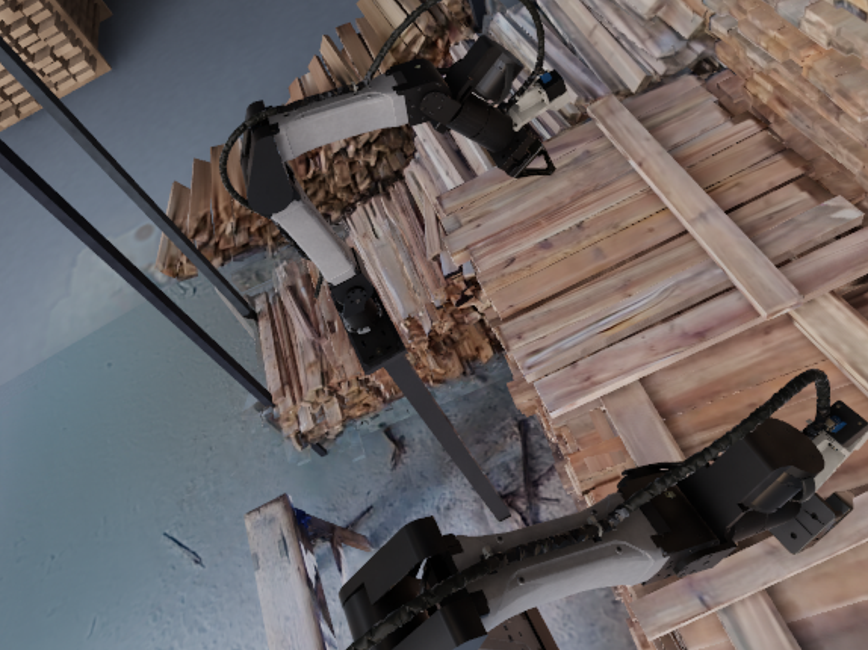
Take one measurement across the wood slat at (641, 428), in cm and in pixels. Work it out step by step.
True span: about 6.1 cm
Endpoints: (621, 441), (660, 417)
Apparent span = sqrt((660 - 621)^2 + (441 - 417)^2) = 46 px
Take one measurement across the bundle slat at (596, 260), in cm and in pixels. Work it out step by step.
True span: about 31.5 cm
Endpoints: (496, 309), (678, 220)
Apparent span = sqrt((678 - 496)^2 + (309 - 220)^2) = 203 px
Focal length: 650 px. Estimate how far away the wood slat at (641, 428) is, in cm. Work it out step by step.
Distance = focal length * true span / apparent span = 650 * 6.1 / 46 = 86.2 cm
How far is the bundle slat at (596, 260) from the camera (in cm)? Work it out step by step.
Distance = focal length * true span / apparent span = 650 * 31.5 / 203 = 100.9 cm
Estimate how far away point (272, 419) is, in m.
2.161
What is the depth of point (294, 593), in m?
1.662
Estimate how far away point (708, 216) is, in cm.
97.0
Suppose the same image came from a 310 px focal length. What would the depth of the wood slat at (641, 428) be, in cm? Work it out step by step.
Distance = focal length * true span / apparent span = 310 * 6.1 / 46 = 41.1 cm
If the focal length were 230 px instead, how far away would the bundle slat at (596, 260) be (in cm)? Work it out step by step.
Distance = focal length * true span / apparent span = 230 * 31.5 / 203 = 35.7 cm
